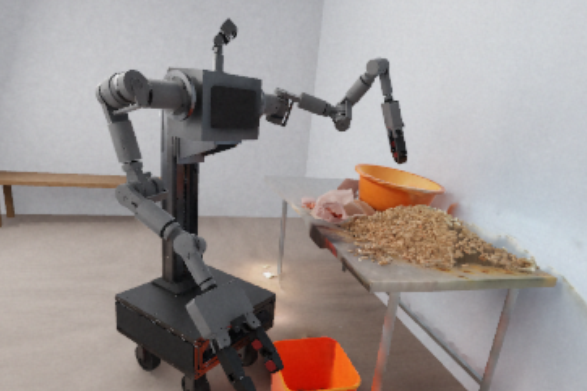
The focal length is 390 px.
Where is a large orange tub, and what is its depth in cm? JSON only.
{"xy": [391, 185], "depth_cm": 192.6}
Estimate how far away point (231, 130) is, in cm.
148.0
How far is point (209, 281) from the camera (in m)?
1.116
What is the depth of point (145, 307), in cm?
164.5
